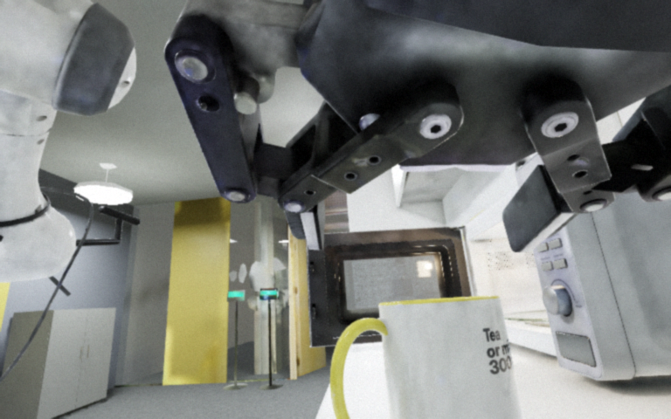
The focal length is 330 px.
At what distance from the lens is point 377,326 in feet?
0.695

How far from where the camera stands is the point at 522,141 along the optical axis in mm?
85

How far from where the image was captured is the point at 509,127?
0.266ft

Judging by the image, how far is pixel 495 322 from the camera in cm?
19.6

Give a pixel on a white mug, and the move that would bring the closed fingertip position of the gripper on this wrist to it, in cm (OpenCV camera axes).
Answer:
(461,380), offset (3.3, 7.7, 1.5)

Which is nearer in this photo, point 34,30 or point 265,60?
point 265,60

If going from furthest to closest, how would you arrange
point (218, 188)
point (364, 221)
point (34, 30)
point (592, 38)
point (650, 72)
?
point (364, 221) → point (34, 30) → point (218, 188) → point (650, 72) → point (592, 38)

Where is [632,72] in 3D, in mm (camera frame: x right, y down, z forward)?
(61, -28, 67)

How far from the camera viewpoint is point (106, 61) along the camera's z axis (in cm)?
27.7

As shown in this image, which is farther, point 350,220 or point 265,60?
point 350,220

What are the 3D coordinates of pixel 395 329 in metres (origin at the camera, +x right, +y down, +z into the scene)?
(0.038, 0.076, 0.206)

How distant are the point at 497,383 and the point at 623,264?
24.5 cm

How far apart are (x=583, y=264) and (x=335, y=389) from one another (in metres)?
0.285

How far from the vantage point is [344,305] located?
2.362ft

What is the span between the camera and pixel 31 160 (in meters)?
0.386

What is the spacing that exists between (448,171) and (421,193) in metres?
0.316

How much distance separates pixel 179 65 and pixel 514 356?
590 millimetres

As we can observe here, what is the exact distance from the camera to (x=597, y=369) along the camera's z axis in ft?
1.021
